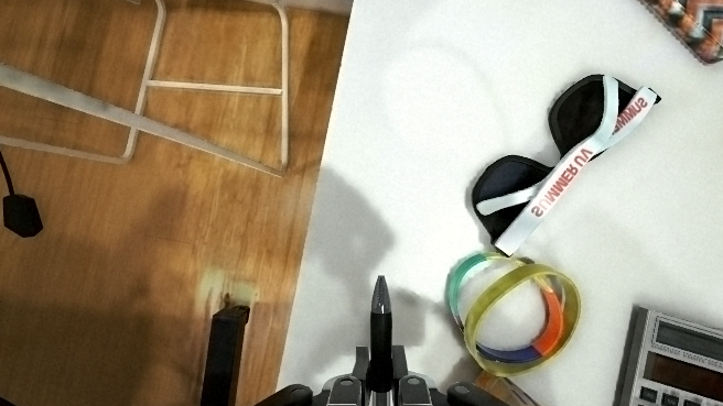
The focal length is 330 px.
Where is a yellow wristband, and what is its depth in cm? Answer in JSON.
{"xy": [484, 298], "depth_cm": 18.9}
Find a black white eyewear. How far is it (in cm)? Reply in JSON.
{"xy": [496, 203], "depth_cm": 19.7}
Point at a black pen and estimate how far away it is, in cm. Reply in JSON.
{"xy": [377, 362], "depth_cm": 16.3}
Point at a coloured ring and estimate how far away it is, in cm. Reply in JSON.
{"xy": [530, 355], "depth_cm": 19.7}
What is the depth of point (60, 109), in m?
0.983
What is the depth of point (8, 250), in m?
0.939
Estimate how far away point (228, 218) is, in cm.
94.7
